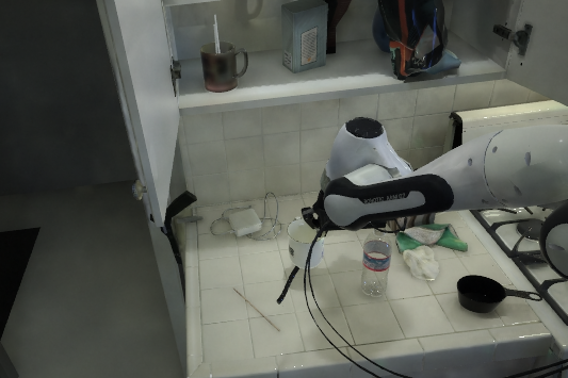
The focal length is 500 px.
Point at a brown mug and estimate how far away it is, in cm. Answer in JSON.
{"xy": [220, 71], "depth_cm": 107.1}
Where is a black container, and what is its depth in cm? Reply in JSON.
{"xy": [492, 295], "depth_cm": 115.0}
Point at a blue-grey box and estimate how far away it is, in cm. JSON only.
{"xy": [302, 56], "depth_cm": 113.2}
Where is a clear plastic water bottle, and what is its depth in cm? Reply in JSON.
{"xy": [379, 253], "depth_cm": 110.4}
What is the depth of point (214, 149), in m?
1.45
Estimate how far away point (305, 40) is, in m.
1.11
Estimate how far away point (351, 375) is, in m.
1.07
